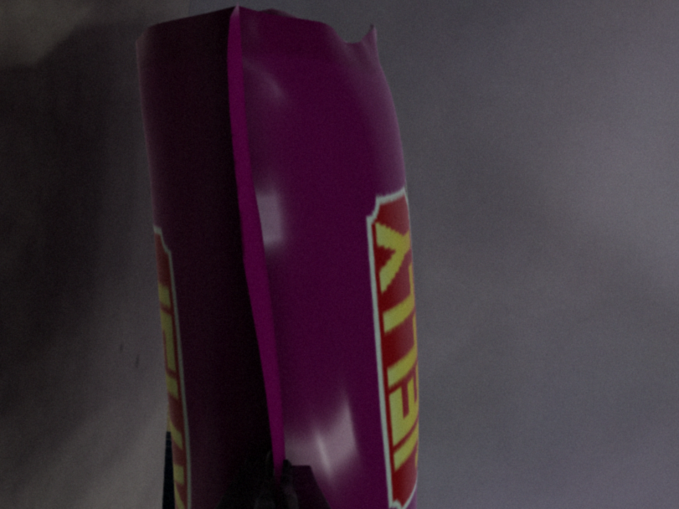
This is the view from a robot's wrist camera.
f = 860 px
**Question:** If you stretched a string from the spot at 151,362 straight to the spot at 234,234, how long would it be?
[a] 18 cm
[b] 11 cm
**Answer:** a

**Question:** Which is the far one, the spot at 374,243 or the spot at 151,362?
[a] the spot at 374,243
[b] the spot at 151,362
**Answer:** b

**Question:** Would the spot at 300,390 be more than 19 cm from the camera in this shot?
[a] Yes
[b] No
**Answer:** b

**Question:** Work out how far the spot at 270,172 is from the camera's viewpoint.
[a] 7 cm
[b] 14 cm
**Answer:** b

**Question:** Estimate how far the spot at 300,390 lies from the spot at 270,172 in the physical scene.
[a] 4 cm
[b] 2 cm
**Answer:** a

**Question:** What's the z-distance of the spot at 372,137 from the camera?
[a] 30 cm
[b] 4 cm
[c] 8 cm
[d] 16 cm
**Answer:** d

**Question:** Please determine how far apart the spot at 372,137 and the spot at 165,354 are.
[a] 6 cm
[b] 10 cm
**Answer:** a

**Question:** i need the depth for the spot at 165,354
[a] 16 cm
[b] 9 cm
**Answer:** a

